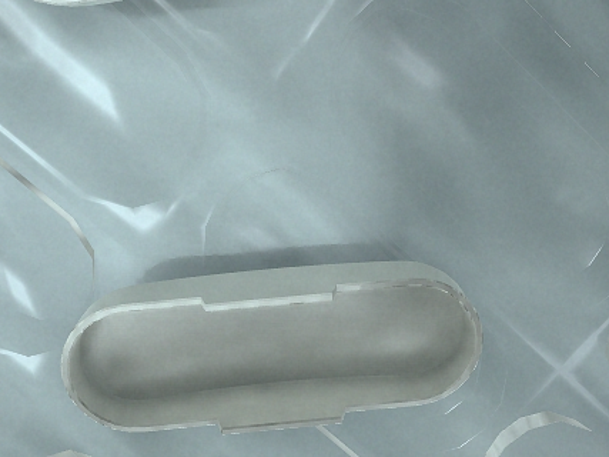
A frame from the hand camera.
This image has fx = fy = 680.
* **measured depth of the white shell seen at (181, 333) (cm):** 11.8
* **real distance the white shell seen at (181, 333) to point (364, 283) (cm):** 3.4
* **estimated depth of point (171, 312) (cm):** 11.7
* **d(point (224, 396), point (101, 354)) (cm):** 2.2
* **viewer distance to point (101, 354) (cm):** 11.6
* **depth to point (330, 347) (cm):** 12.1
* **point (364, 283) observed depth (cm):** 10.8
